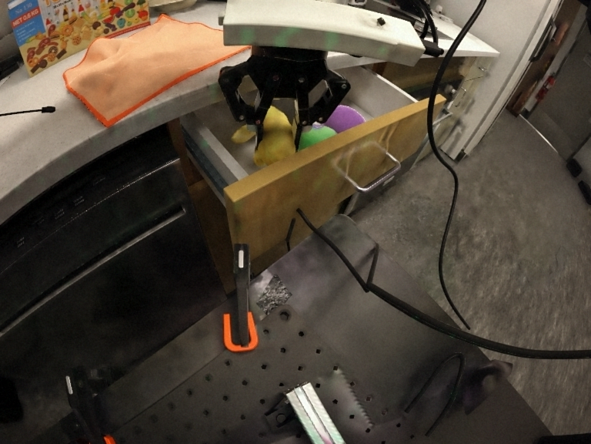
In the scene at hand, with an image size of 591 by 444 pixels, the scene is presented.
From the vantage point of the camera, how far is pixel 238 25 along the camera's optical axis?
0.12 metres

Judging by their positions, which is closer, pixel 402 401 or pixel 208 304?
pixel 402 401

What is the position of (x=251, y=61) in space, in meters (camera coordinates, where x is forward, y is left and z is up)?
(0.217, 0.042, 0.153)

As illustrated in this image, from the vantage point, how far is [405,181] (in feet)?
4.84

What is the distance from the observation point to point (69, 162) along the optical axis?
0.20 meters

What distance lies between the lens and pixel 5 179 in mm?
158

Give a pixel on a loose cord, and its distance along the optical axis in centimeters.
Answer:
(408, 410), 21.2 centimeters

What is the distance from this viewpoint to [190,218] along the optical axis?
1.250ft

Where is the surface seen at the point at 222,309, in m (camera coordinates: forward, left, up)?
(0.268, 0.080, -0.095)

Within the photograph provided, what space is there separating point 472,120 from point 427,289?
1.17m

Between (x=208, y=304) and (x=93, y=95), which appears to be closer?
(x=93, y=95)

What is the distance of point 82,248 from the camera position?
0.837 ft

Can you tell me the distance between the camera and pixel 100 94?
228 mm

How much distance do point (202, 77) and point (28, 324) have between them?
0.46m

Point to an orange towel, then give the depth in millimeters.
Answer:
[173, 46], 310 millimeters

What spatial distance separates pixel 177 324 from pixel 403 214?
118.6cm

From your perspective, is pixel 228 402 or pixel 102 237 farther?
pixel 102 237

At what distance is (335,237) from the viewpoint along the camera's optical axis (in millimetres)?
334

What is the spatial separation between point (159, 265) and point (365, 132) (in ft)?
1.28
